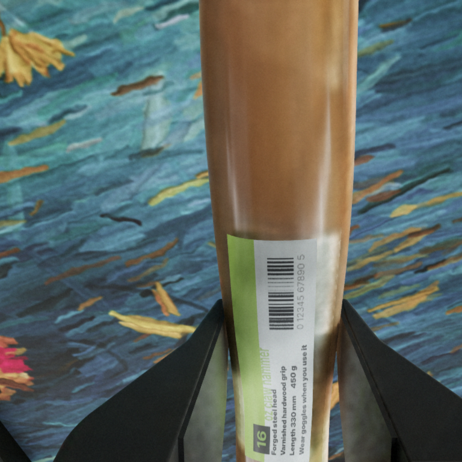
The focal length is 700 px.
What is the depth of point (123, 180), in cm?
24.7
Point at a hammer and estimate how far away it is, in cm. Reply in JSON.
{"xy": [280, 59], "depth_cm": 12.8}
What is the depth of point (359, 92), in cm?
22.7
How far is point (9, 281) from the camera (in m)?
0.27
